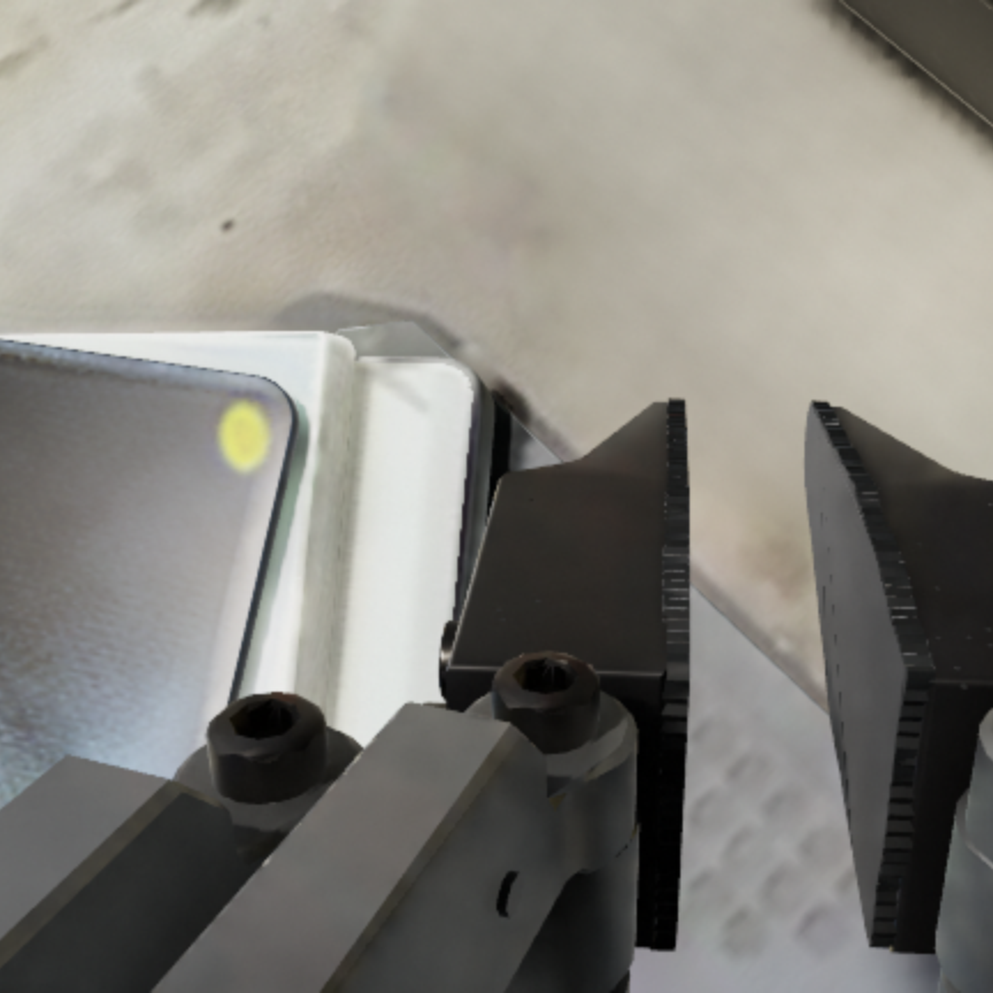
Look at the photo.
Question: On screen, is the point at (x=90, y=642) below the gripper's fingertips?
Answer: Yes.

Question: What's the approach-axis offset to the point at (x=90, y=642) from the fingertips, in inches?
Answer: 1.7 inches or so.

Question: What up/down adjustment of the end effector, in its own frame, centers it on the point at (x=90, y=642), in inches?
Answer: The up/down move of the end effector in its own frame that lines it up with the point at (x=90, y=642) is 2.0 inches down.

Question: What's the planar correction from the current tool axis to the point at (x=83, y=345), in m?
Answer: The sideways and vertical offset from the gripper's axis to the point at (x=83, y=345) is 0.099 metres to the left and 0.018 metres down.

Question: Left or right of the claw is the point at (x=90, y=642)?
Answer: From what I can see, left.

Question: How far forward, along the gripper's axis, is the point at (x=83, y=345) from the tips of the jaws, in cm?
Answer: Close to 7.7 centimetres.

